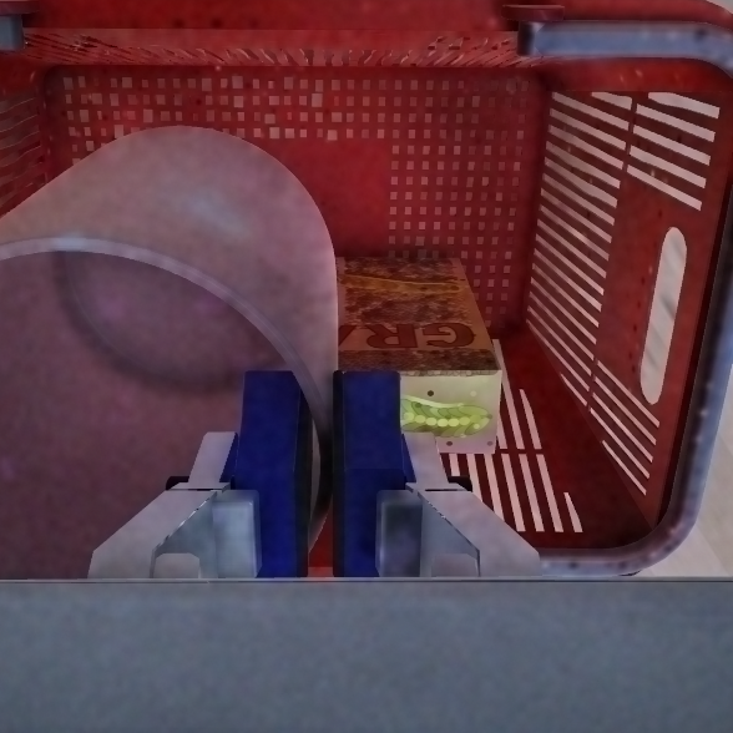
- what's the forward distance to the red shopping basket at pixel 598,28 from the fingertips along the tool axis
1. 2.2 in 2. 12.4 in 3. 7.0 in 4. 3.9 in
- 4
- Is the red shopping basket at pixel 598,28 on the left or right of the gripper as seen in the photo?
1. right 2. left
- 1
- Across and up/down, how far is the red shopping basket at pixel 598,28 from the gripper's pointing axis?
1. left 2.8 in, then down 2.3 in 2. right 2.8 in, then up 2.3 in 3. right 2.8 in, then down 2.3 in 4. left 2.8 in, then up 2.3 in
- 2
